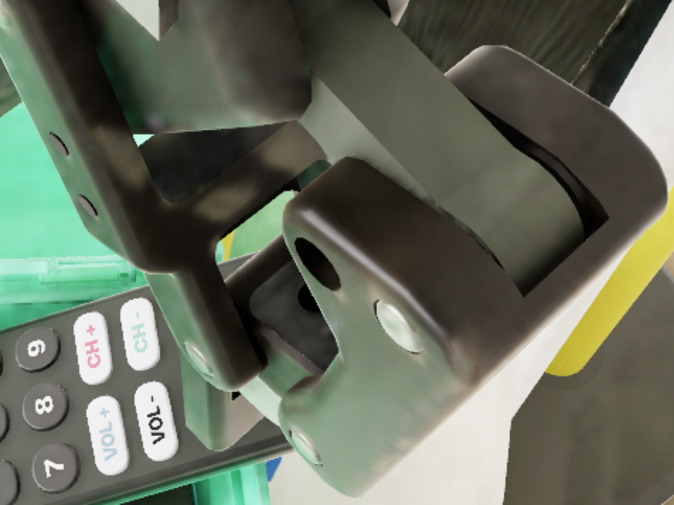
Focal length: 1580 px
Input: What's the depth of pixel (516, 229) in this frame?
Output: Approximately 0.13 meters.
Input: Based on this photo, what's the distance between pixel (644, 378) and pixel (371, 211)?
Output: Approximately 1.34 meters.
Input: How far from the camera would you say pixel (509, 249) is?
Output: Approximately 0.13 meters.
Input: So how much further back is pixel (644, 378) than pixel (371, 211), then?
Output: Approximately 1.31 meters.
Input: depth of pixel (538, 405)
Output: Approximately 1.41 meters.
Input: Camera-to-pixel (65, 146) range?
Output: Approximately 0.16 meters.
